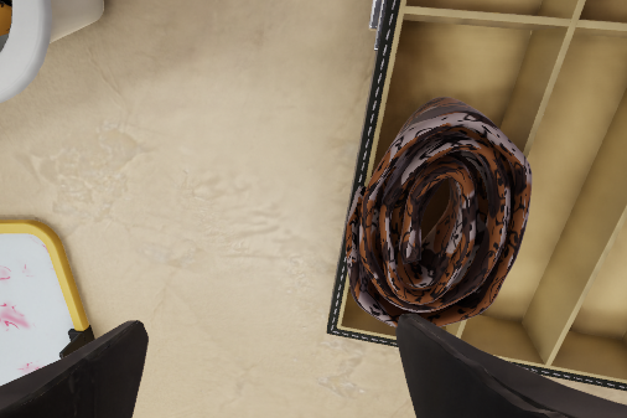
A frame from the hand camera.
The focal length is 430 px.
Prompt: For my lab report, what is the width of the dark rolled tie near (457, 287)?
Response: ~7.1 centimetres.

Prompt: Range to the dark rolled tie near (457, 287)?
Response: ~19.8 centimetres.

